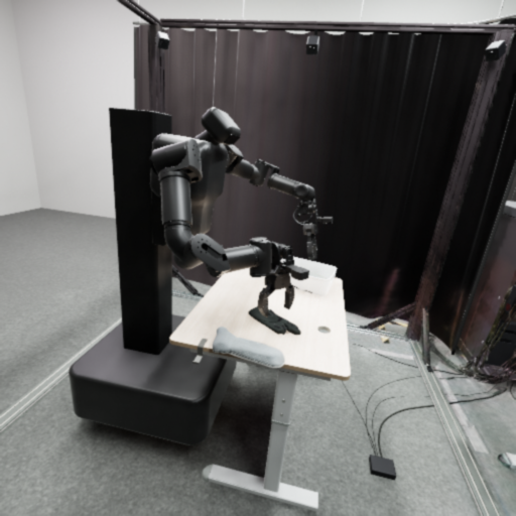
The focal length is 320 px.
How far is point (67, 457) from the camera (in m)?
1.298
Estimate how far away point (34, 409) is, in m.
1.499
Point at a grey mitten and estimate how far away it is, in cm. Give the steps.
Location: (256, 350)
Edges: (214, 338), (285, 357)
Size in the image = √((285 − 214)² + (357 − 338)²) = 73 px
Physical size ≈ 23.0 cm
Distance from the camera = focal length × physical size / size in the image = 320 × 23.0 / 73 = 100.8 cm
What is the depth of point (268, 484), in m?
1.203
